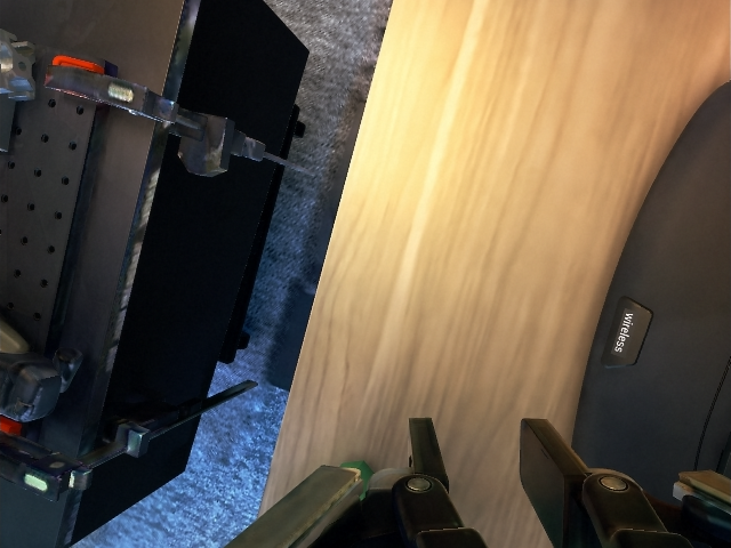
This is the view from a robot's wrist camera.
How far does the spot at pixel <62, 3> sit to either side of the jaws? Spell it out.
left by two hundred sixty-four millimetres
I need to line up with the spot at pixel <407, 0>. How far sideways? Spell it out.
left by eleven millimetres
Please find the distance between the spot at pixel <67, 39> and the gripper's fingertips. Spell it out.
four hundred ten millimetres
What is the depth value of the spot at pixel <407, 0>? Spell it out.
three hundred thirty millimetres
